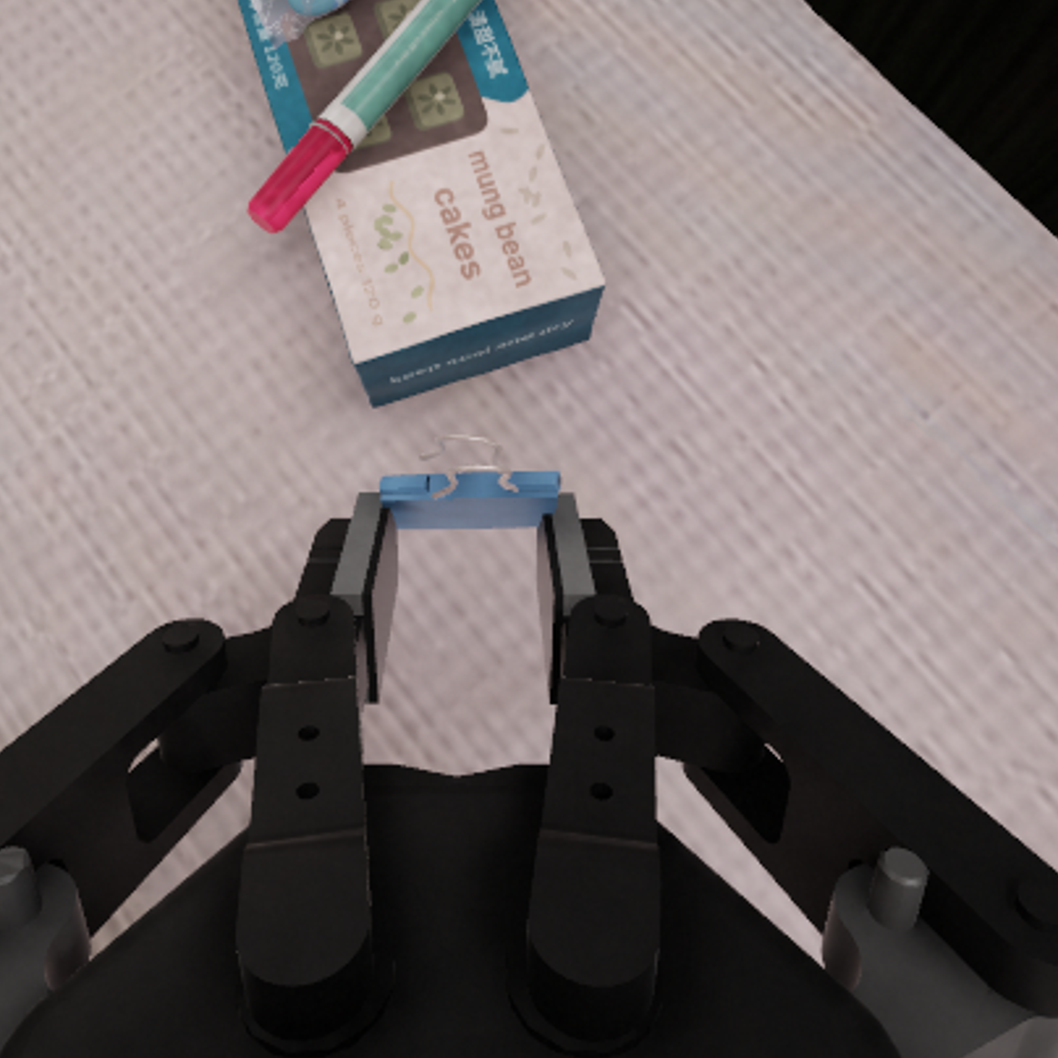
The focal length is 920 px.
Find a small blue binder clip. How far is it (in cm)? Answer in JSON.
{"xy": [477, 496], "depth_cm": 16.1}
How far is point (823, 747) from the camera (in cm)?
11.3
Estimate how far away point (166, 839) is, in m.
0.127
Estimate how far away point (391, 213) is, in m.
0.328
